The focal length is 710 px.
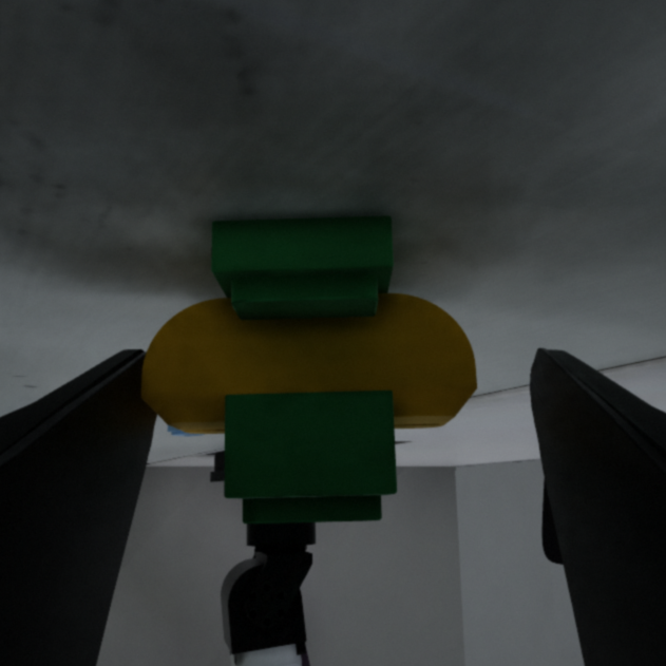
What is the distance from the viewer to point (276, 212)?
124 mm

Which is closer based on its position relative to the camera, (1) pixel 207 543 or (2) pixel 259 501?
(2) pixel 259 501

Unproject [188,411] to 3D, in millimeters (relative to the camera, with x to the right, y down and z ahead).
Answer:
(-28, 15, 137)

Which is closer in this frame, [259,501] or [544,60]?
[544,60]

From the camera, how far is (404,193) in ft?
0.386

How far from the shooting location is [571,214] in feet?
0.421

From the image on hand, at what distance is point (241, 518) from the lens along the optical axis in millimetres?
937

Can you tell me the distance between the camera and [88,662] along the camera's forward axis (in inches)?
4.80

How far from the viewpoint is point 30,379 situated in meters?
0.277

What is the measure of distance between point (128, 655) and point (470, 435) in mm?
536

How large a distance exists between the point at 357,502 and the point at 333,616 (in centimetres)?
91.1

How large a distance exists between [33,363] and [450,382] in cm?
16.9

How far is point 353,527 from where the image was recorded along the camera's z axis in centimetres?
101.2

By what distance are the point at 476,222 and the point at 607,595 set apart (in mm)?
66

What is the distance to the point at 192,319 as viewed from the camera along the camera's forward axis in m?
0.139

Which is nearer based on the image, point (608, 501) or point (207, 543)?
point (608, 501)

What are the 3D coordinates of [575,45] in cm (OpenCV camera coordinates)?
(2.7, -3.2, 8.0)
